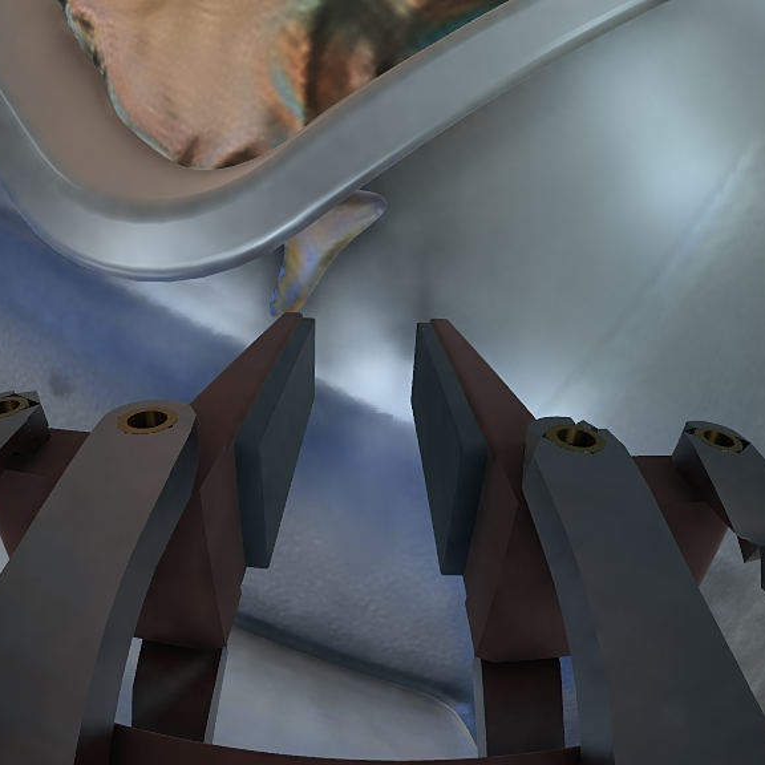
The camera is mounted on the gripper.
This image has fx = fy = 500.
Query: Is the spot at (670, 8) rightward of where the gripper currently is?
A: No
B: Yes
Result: B
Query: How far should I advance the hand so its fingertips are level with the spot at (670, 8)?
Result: 1.7 cm
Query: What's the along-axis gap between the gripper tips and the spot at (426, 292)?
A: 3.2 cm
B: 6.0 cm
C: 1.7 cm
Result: C
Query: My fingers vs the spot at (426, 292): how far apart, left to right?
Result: 1.5 cm to the right
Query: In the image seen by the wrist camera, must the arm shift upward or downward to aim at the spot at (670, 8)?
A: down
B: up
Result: B
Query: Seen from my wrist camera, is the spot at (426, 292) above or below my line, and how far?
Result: 1.3 cm up
